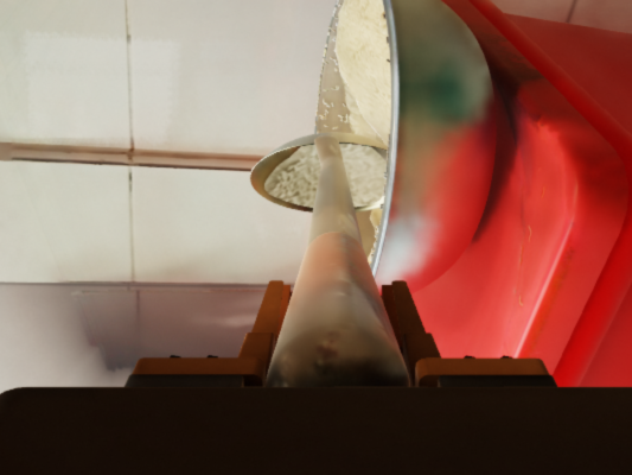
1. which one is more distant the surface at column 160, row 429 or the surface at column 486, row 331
surface at column 486, row 331
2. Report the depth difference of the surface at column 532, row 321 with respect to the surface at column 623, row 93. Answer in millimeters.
-119
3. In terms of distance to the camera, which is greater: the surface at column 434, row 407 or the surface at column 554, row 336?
surface at column 554, row 336
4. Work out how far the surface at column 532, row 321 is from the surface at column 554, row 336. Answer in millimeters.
28
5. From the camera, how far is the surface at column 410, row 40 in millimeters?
558
